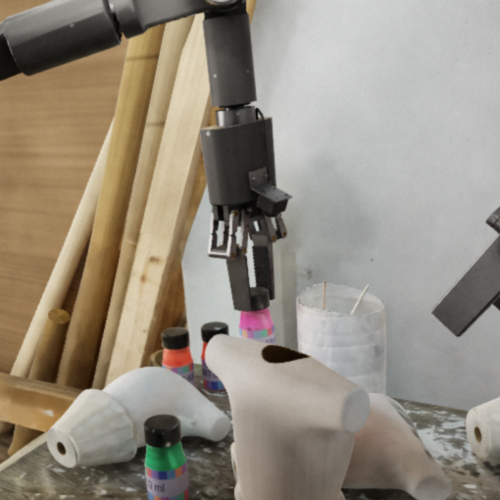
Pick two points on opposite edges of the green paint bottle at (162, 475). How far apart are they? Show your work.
True size ≈ 3.9 cm
Endpoints: (146, 477), (187, 473)
Size in pixels = √((187 − 146)² + (477 − 473)²) = 41 px
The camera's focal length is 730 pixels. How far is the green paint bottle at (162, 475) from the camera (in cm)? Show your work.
Depth = focal length × true size ÷ size in pixels = 730 × 3.9 ÷ 41 = 69.4 cm
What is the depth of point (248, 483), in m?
0.571
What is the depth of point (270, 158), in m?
0.788
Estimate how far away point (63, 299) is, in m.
1.577
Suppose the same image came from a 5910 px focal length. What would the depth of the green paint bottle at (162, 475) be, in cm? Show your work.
Depth = focal length × true size ÷ size in pixels = 5910 × 3.9 ÷ 41 = 562.2 cm
